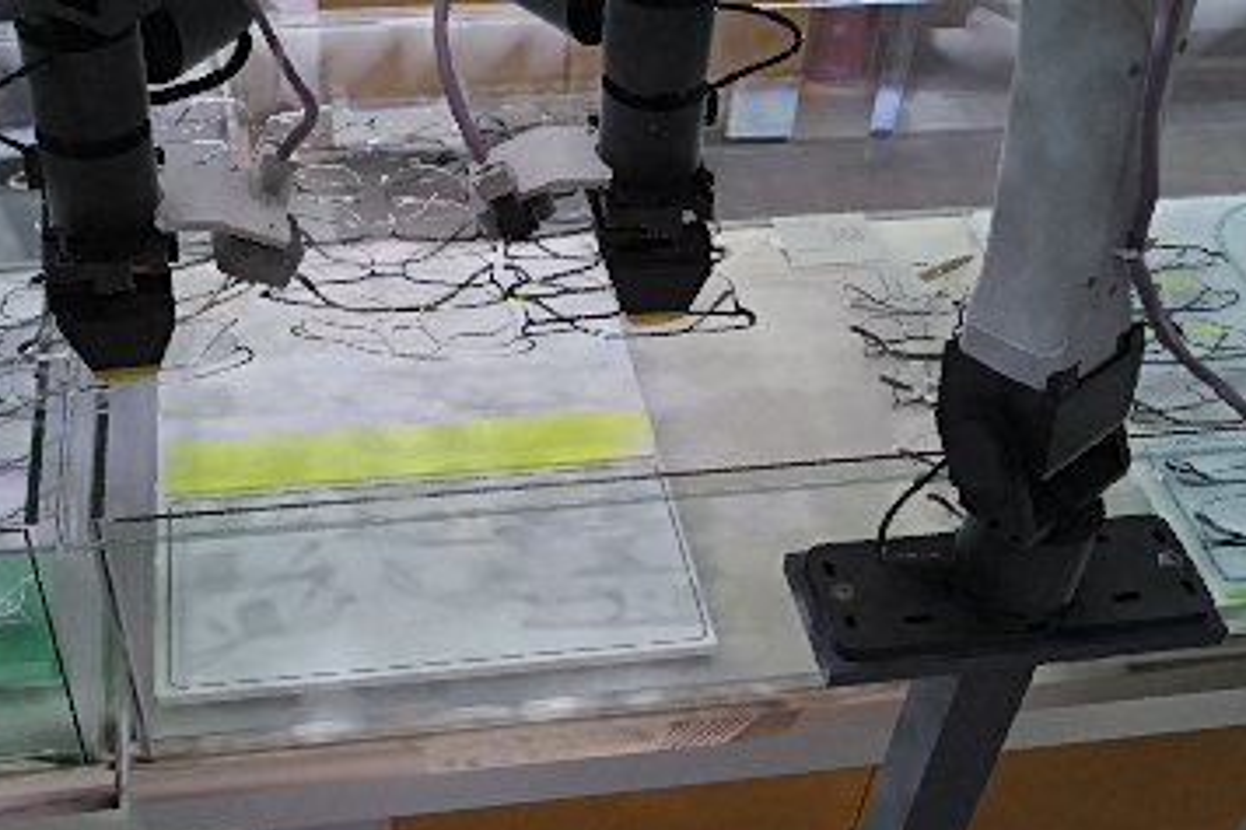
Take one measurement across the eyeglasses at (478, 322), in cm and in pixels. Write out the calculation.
Actual span: about 5.7 cm
Edges: (423, 322), (518, 322)
Span in the image = 518 - 423 = 95 px
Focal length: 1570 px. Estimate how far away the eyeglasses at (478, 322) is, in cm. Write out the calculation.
Depth = focal length * actual span / span in the image = 1570 * 5.7 / 95 = 94.2 cm
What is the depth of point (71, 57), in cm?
72.2
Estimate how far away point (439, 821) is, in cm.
122.8
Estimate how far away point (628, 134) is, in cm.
83.2
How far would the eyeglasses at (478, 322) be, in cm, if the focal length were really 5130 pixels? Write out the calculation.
Depth = focal length * actual span / span in the image = 5130 * 5.7 / 95 = 307.8 cm
